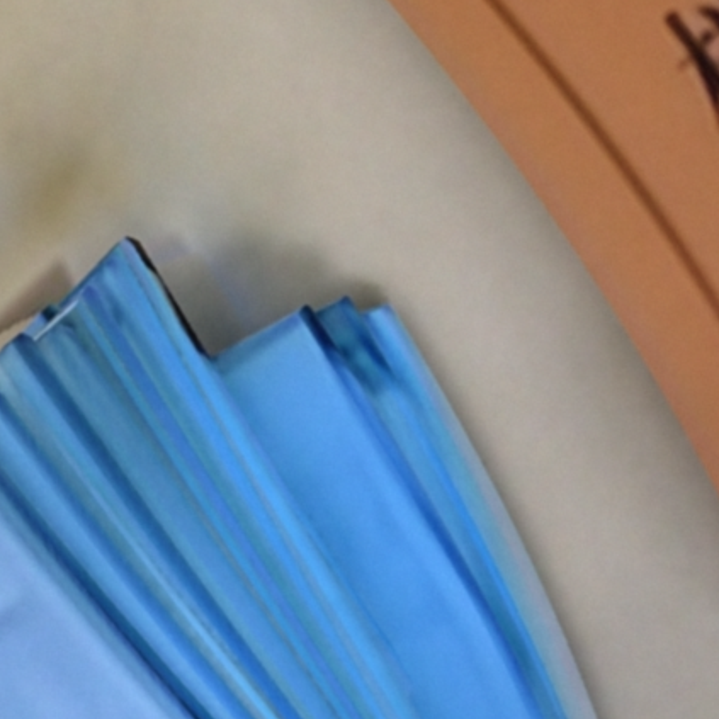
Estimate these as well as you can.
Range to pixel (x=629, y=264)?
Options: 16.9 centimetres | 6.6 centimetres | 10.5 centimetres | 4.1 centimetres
16.9 centimetres

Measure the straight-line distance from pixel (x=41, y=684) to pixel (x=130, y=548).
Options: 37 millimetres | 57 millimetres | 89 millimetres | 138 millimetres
57 millimetres

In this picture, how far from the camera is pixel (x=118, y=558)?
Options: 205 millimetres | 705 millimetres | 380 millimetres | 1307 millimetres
205 millimetres

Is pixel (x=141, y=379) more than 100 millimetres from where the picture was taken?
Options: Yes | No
Yes

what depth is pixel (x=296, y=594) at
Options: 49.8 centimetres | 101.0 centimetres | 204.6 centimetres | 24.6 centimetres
24.6 centimetres

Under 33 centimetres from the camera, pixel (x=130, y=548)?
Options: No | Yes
Yes

